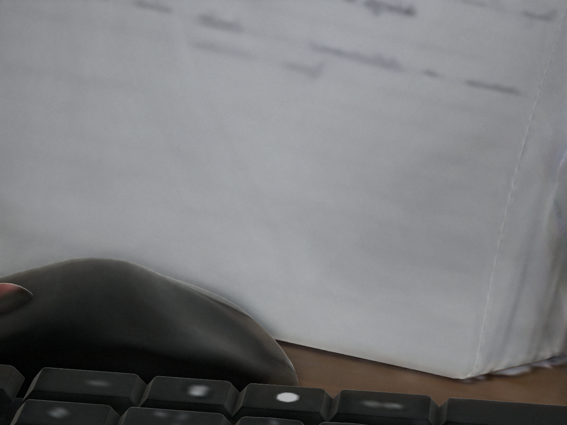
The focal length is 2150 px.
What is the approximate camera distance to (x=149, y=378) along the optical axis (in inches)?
21.77

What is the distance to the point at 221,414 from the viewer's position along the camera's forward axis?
1.688 ft

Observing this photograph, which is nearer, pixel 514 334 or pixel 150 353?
pixel 150 353

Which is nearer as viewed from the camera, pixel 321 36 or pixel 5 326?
pixel 5 326

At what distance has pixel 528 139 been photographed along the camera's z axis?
612 mm

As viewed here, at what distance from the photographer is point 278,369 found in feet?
1.903

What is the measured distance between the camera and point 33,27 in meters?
0.646

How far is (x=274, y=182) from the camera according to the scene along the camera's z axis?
621 mm

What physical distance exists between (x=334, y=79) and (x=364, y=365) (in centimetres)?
8.7

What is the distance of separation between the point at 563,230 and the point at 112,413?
162 mm

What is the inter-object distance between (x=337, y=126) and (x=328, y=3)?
3.7cm

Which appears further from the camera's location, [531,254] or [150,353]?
[531,254]

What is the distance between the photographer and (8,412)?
0.539 metres

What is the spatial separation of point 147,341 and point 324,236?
7.8 centimetres

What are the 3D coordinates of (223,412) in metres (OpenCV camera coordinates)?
(-0.014, 0.048, 0.519)

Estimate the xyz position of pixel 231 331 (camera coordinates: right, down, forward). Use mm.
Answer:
(-14, 33, 590)

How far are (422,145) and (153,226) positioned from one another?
0.083 meters

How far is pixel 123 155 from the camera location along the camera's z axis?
2.080 feet

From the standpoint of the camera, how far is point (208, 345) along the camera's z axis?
1.866 ft

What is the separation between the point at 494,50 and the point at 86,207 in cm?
12.9

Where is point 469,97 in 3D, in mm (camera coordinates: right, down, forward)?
(54, -33, 618)
